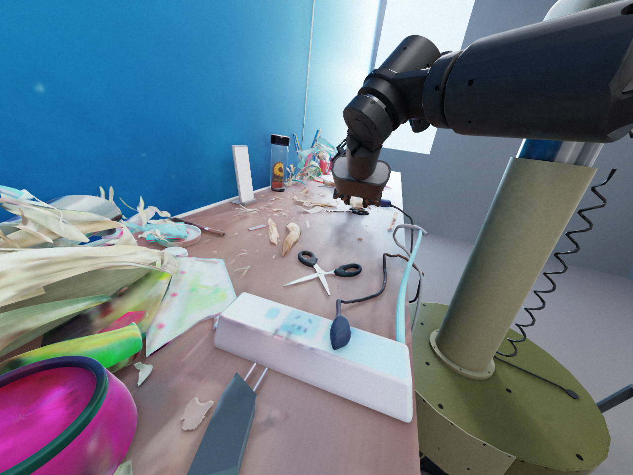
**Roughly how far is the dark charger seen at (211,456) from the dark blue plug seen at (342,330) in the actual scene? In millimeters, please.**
124

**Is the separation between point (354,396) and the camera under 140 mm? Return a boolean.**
False

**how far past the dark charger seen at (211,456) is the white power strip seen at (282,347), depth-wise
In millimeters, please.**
75

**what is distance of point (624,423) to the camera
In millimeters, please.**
1055

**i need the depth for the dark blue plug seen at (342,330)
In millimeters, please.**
223

